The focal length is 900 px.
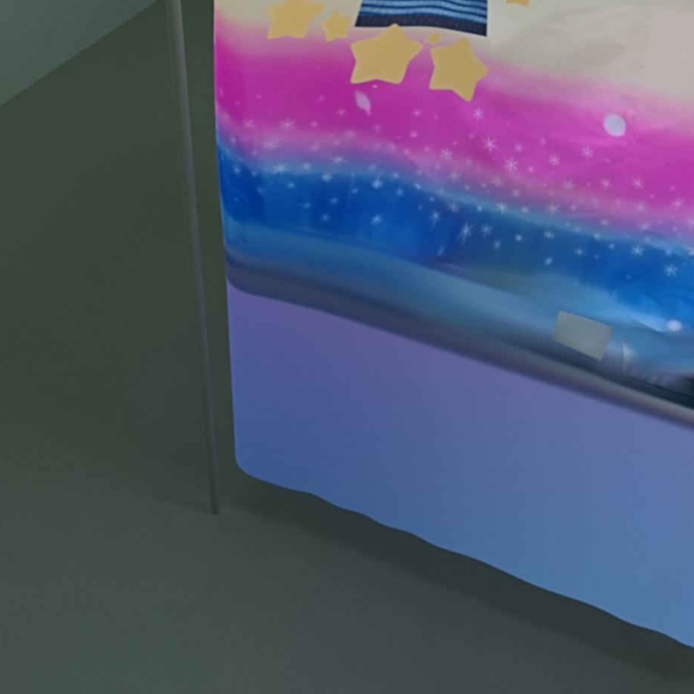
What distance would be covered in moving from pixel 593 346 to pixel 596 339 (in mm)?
15

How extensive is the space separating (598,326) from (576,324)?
0.112 ft

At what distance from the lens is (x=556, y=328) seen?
140.4 cm

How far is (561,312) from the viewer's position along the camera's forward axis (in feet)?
4.53

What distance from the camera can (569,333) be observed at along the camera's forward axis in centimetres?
139.8

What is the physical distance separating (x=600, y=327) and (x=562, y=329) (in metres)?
0.06

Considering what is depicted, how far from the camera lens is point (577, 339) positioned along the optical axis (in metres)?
1.40

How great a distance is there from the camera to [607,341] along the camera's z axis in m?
1.37

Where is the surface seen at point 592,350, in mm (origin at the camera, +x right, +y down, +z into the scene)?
(379, 5, 1397)

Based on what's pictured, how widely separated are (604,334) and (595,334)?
0.01m

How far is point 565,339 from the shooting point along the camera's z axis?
1.41 m

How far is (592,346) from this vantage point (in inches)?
54.82

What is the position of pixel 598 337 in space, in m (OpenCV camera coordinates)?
(0.383, -0.014, 1.377)

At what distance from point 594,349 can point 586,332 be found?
0.03 metres

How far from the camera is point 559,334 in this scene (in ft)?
4.62

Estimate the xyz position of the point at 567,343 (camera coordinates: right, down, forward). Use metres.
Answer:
(0.344, -0.005, 1.412)

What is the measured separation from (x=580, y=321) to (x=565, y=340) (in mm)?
48

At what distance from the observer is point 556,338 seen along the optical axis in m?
1.42
